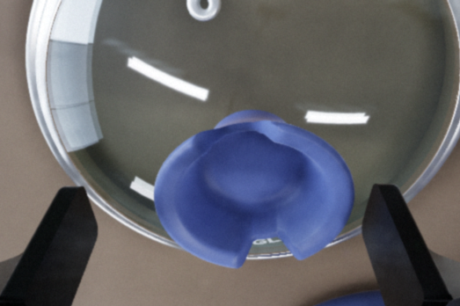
the surface at (11,198) side relative to gripper (left/right):
Left.
the surface at (112,291) side relative to gripper (left/right):
Left.
jaw tips to the surface at (11,198) forward along the approach axis:
4.7 cm.
